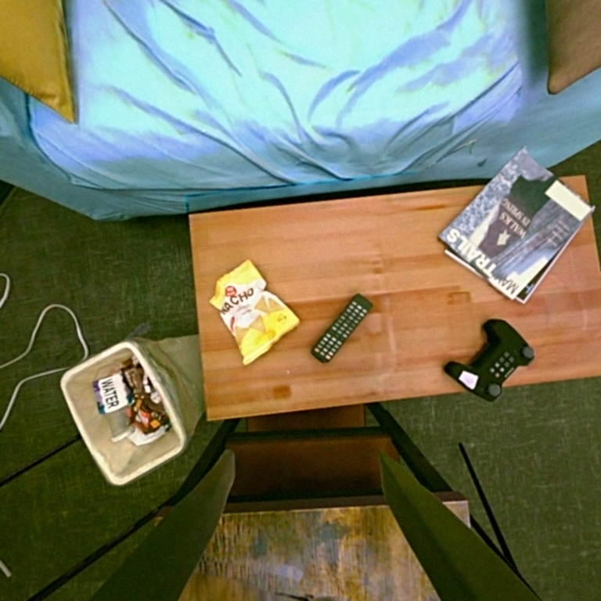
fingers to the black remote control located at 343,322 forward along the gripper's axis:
11 inches.
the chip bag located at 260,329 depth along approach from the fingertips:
10 inches.
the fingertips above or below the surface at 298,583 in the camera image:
Above.
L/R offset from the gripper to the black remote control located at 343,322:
3 inches right.
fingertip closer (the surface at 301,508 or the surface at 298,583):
The surface at 301,508.
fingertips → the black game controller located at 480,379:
17 inches.
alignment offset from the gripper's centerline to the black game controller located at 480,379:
14 inches right and 2 inches down.
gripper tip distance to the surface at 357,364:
12 inches.
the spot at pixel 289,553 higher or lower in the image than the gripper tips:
Lower.
